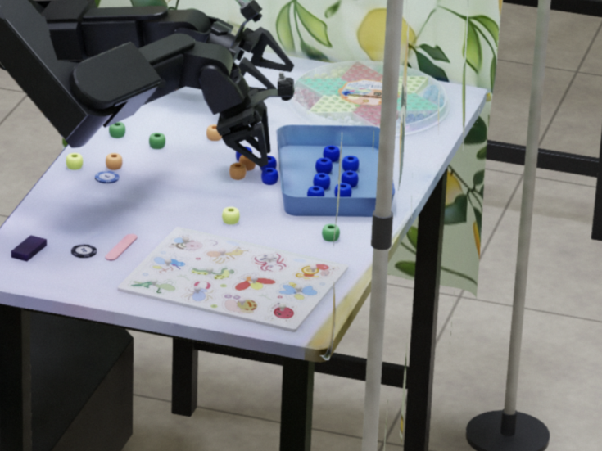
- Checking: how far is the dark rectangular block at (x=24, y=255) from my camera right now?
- 4.23m.
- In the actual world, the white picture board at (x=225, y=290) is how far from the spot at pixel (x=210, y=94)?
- 0.41m.
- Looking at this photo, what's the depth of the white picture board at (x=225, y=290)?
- 4.15m.
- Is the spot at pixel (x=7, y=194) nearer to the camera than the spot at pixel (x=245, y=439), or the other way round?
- The spot at pixel (x=245, y=439).
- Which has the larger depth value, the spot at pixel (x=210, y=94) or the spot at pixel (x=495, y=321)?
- The spot at pixel (x=495, y=321).
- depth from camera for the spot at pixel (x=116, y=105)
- 4.22m.
